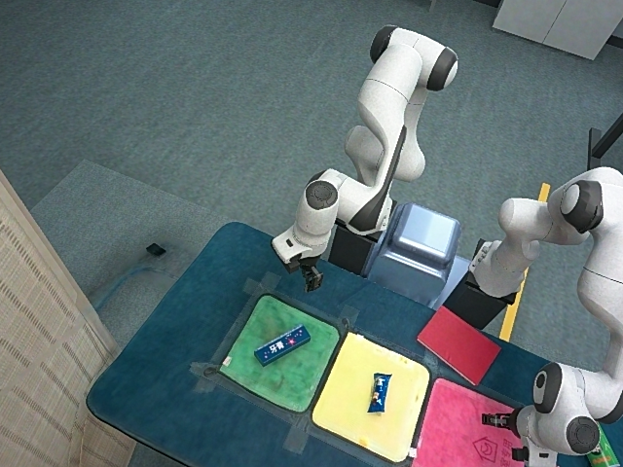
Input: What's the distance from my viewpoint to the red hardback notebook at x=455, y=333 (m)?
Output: 1.42 m.
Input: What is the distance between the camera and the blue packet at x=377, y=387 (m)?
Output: 1.27 m.
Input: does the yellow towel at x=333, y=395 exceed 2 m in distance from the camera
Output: Nope.
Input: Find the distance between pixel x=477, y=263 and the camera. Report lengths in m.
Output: 1.58 m.
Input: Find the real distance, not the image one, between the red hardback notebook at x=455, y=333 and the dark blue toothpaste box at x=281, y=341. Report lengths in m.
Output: 0.55 m.
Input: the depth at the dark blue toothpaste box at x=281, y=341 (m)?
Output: 1.32 m.
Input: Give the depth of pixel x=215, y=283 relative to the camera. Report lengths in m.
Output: 1.45 m.
